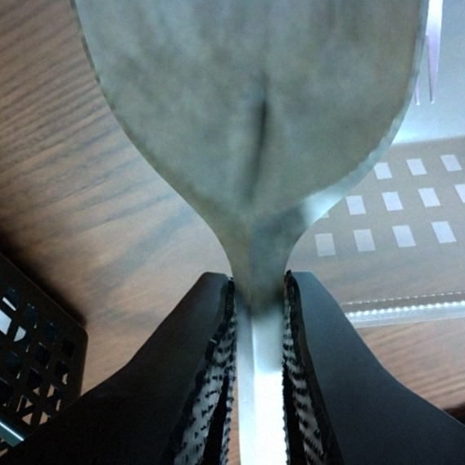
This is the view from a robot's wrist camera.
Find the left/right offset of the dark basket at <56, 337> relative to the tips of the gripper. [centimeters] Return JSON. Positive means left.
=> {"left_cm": 10}
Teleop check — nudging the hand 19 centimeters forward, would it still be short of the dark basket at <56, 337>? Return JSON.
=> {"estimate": false}
